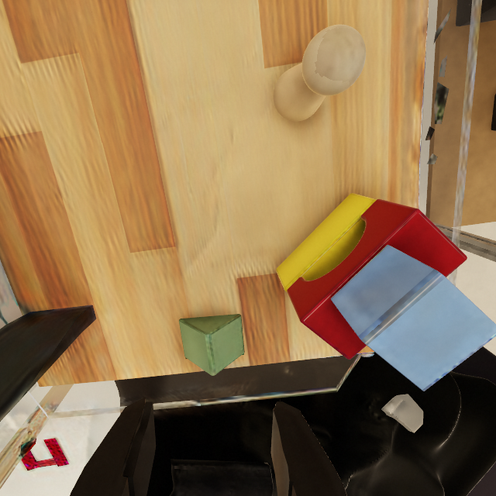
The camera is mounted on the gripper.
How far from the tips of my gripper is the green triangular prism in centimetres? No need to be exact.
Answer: ~5 cm
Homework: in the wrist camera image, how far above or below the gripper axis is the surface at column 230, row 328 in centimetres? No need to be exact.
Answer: 1 cm up
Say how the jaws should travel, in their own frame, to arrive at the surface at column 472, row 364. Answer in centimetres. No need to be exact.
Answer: 29 cm right, 11 cm down, 18 cm forward
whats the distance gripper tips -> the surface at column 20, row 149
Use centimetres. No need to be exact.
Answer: ~17 cm
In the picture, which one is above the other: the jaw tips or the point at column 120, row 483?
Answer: The jaw tips
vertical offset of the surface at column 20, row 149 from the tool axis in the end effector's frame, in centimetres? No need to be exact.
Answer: 12 cm up
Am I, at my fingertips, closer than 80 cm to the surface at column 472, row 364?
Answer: Yes
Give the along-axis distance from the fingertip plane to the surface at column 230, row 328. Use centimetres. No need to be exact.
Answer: ~6 cm
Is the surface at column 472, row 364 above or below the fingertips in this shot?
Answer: Above
